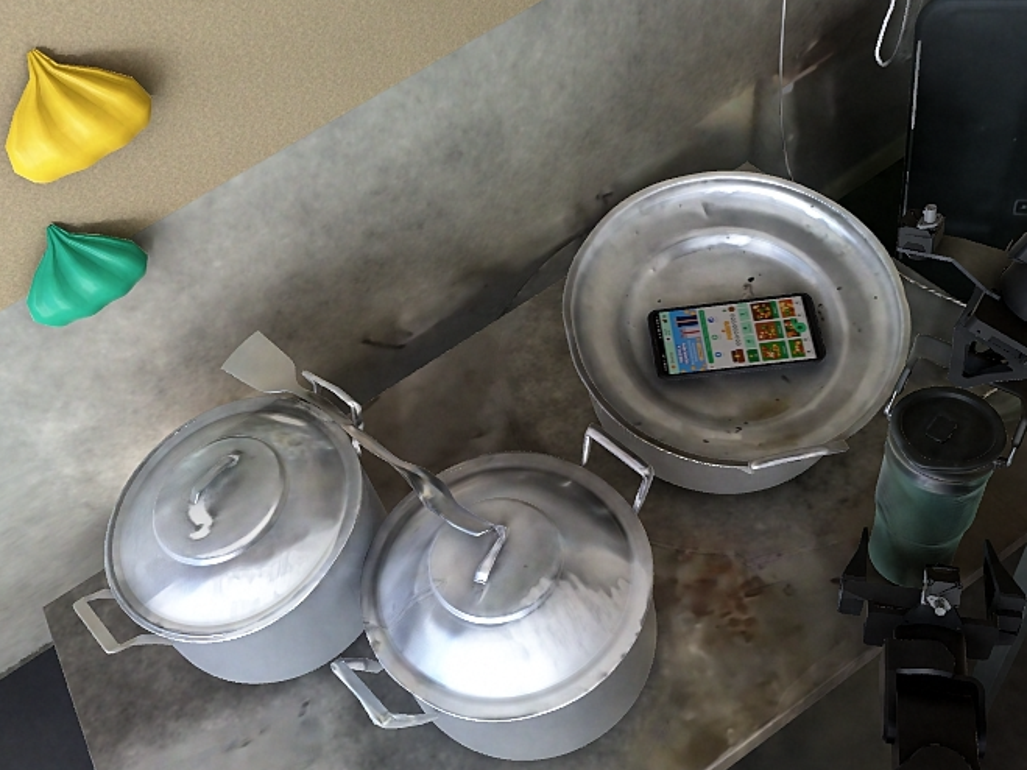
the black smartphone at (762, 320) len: 0.169 m
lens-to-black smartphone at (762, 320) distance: 1.040 m
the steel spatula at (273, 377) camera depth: 1.090 m
